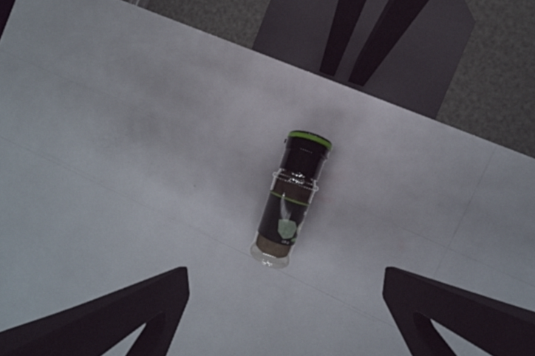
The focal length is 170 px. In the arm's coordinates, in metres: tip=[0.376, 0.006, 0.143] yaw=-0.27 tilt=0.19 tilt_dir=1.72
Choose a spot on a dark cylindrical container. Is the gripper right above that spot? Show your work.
Dark cylindrical container: pixel (310, 148)
Going straight down, the gripper lands at: (287, 233)
Offset right in the picture ≈ 0.019 m
Offset up in the picture ≈ 0.067 m
Picture right, in the arm's axes = (cos(yaw), sin(yaw)) = (cos(-0.27), sin(-0.27)) = (0.964, -0.267)
Picture up, in the arm's axes = (-sin(yaw), cos(yaw)) = (0.267, 0.964)
Move = offset right · picture right + offset up · picture up = 0.019 · (0.964, -0.267) + 0.067 · (0.267, 0.964) = (0.036, 0.060) m
Goal = tip + move = (0.376, 0.006) + (0.036, 0.060) = (0.412, 0.066) m
Distance to move = √(0.036² + 0.060²) = 0.070 m
Lined up (within 0.02 m)? 0.070 ≥ 0.02, so no
